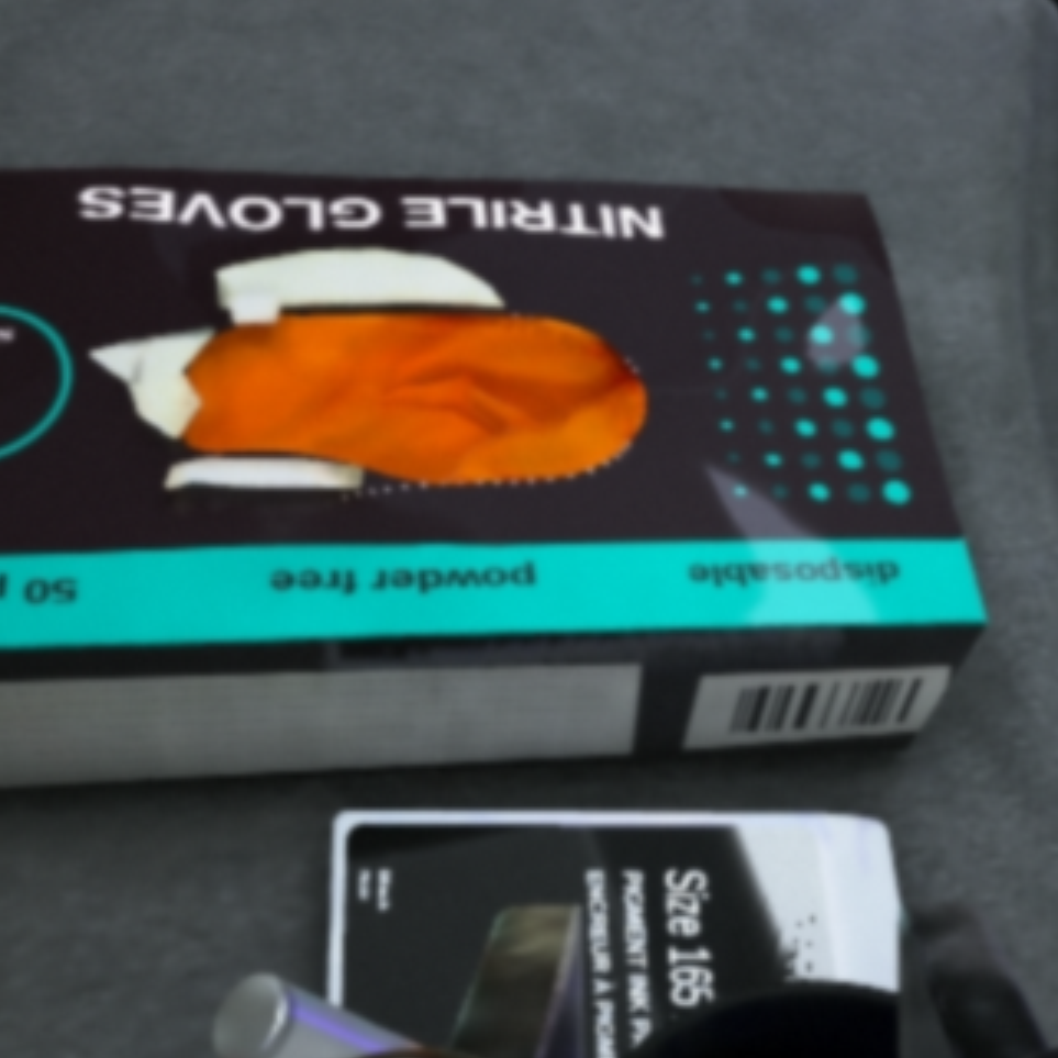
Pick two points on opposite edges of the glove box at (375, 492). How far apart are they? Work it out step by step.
Actual span ≈ 13.9 cm
Edges: (375, 177), (375, 774)
Span in the image = 774 − 177 = 597 px
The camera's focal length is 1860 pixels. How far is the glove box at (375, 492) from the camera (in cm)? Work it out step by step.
Depth = focal length × actual span ÷ span in the image = 1860 × 13.9 ÷ 597 = 43.3 cm
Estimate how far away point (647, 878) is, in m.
0.388
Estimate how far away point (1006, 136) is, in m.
0.577
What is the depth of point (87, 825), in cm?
39.1
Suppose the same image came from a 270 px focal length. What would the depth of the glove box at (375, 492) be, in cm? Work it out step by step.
Depth = focal length × actual span ÷ span in the image = 270 × 13.9 ÷ 597 = 6.3 cm
